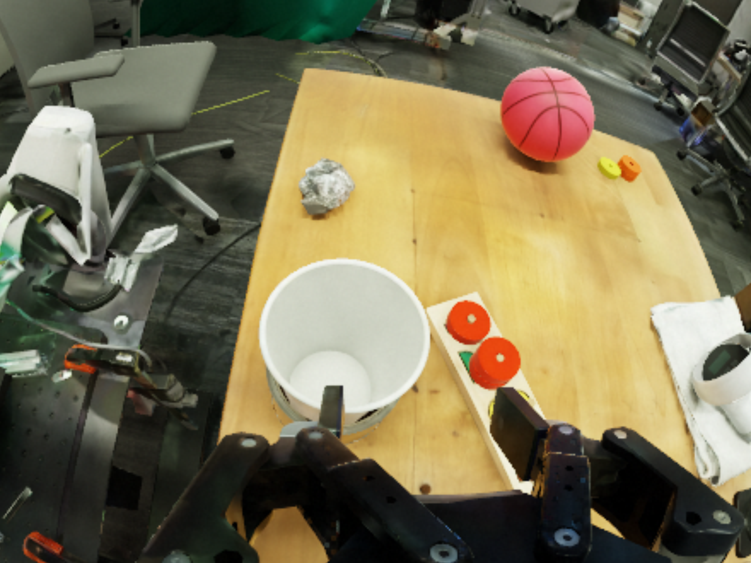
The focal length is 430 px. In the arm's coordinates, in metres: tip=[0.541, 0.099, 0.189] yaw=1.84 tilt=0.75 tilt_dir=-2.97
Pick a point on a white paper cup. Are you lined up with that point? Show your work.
White paper cup: pixel (314, 313)
Spot straight below the gripper: (363, 457)
Gap right in the image ≈ -0.042 m
Gap up in the image ≈ 0.081 m
Image right, in the arm's axes = (cos(yaw), sin(yaw)) = (cos(1.84), sin(1.84)) = (-0.266, 0.964)
Image up, in the arm's axes = (-sin(yaw), cos(yaw)) = (-0.964, -0.266)
Move = gap right × image right + gap up × image up = -0.042 × (-0.266, 0.964) + 0.081 × (-0.964, -0.266) = (-0.067, -0.062) m
Target = tip + move = (0.541, 0.099) + (-0.067, -0.062) = (0.474, 0.037) m
Length of the move = √((-0.067)² + (-0.062)²) = 0.091 m
Lined up (within 0.02 m)? 0.091 ≥ 0.02, so no
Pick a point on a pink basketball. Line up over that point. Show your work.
Pink basketball: pixel (565, 123)
Spot straight below the gripper: (363, 457)
Gap right in the image ≈ 0.217 m
Gap up in the image ≈ 0.326 m
Image right, in the arm's axes = (cos(yaw), sin(yaw)) = (cos(1.84), sin(1.84)) = (-0.266, 0.964)
Image up, in the arm's axes = (-sin(yaw), cos(yaw)) = (-0.964, -0.266)
Move = gap right × image right + gap up × image up = 0.217 × (-0.266, 0.964) + 0.326 × (-0.964, -0.266) = (-0.372, 0.122) m
Target = tip + move = (0.541, 0.099) + (-0.372, 0.122) = (0.169, 0.221) m
Length of the move = √((-0.372)² + 0.122²) = 0.391 m
Lined up before moving (within 0.02 m)? 0.391 ≥ 0.02, so no
